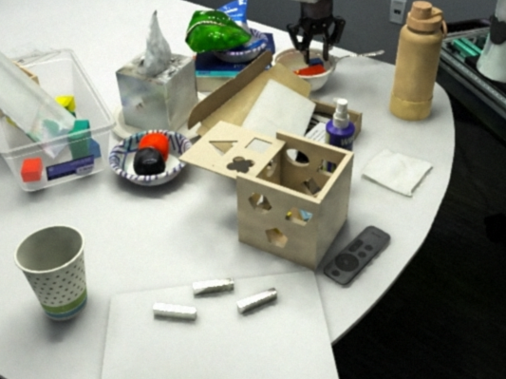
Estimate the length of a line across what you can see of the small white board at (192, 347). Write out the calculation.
Physical size ≈ 30.5 cm
Endpoints: (103, 362), (326, 325)
Size in the image = √((326 − 103)² + (362 − 325)²) = 226 px
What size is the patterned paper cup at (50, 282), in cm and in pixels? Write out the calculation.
Physical size ≈ 13.1 cm
Endpoints: (48, 226), (52, 318)
Size in the image = √((52 − 48)² + (318 − 226)²) = 92 px
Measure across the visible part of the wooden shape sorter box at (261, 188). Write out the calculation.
Physical size ≈ 19.7 cm
Endpoints: (245, 244), (280, 130)
Size in the image = √((280 − 245)² + (244 − 130)²) = 119 px
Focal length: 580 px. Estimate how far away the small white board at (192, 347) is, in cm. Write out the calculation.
Distance from the camera = focal length × physical size ÷ size in the image = 580 × 30.5 ÷ 226 = 78.3 cm
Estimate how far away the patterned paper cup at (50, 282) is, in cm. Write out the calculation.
Distance from the camera = focal length × physical size ÷ size in the image = 580 × 13.1 ÷ 92 = 82.6 cm
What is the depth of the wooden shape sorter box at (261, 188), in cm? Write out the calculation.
Distance from the camera = focal length × physical size ÷ size in the image = 580 × 19.7 ÷ 119 = 96.0 cm
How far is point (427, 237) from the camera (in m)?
2.086
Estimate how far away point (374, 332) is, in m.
1.743
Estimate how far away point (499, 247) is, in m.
2.064
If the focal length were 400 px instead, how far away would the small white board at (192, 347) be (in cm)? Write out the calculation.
Distance from the camera = focal length × physical size ÷ size in the image = 400 × 30.5 ÷ 226 = 54.0 cm
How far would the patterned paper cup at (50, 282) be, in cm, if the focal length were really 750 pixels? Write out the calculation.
Distance from the camera = focal length × physical size ÷ size in the image = 750 × 13.1 ÷ 92 = 106.8 cm
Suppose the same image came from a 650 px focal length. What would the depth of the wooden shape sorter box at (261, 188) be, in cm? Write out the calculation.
Distance from the camera = focal length × physical size ÷ size in the image = 650 × 19.7 ÷ 119 = 107.6 cm
